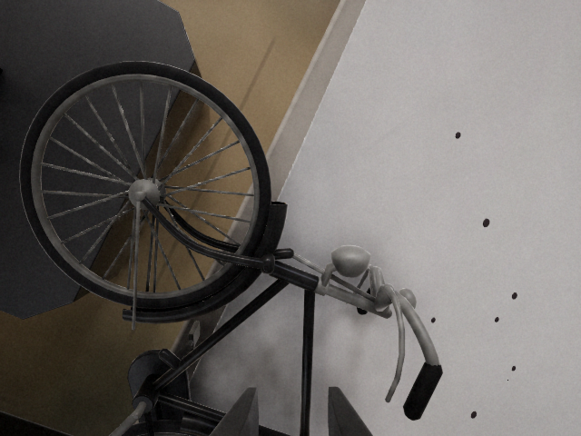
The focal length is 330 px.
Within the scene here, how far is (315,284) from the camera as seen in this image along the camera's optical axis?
96 millimetres

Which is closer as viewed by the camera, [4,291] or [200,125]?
[4,291]

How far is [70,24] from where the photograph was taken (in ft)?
1.840

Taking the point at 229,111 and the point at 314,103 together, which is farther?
the point at 314,103

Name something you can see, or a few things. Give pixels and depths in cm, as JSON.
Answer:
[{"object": "black model bicycle", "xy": [160, 372], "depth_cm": 11.1}]

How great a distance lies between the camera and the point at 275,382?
12.9cm

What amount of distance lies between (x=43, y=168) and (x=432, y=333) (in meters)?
0.662

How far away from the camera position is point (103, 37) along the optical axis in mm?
569

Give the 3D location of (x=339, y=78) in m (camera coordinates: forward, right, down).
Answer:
(0.124, 0.019, -0.052)

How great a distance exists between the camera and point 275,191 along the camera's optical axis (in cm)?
12.6

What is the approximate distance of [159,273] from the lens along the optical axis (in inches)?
33.02

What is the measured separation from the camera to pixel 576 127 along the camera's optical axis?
13.9 centimetres

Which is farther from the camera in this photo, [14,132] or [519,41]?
[14,132]

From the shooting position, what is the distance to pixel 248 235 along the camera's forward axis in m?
0.094

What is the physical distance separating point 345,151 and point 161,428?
0.114 meters

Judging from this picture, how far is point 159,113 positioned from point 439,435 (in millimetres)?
604

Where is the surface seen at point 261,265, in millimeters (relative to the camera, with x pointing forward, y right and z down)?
(91, -8, 13)

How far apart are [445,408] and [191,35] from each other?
908 mm
